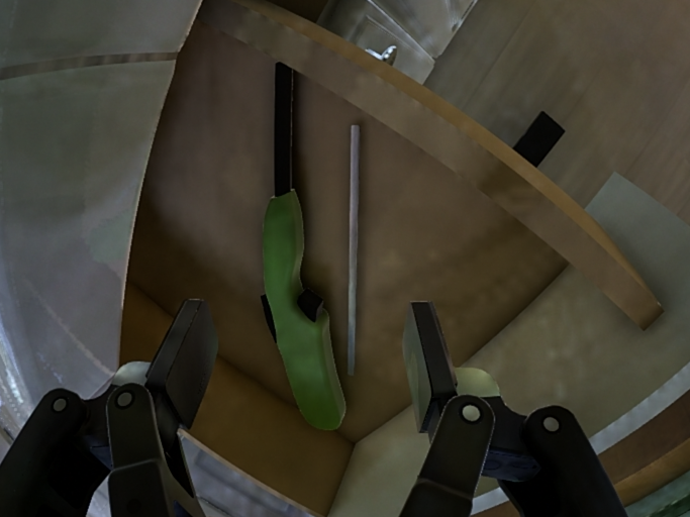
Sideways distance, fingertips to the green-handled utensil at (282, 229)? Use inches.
left by 0.9 inches

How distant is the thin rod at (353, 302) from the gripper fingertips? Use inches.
4.3 inches

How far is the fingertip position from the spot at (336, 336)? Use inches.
5.3 inches

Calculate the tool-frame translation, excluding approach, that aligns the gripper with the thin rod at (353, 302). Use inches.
right by 0.7 inches and down by 2.6 inches

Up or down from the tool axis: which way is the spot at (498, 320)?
down

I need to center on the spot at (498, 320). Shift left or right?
right

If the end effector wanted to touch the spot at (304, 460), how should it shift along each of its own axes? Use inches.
left by 0.8 inches, down by 8.2 inches and forward by 1.7 inches

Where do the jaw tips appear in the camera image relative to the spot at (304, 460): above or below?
above

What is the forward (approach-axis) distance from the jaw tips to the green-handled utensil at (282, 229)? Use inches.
3.4 inches

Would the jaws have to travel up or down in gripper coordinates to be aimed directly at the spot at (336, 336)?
down

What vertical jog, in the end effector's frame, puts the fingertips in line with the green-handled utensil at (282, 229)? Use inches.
down by 0.6 inches

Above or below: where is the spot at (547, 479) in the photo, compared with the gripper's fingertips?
below

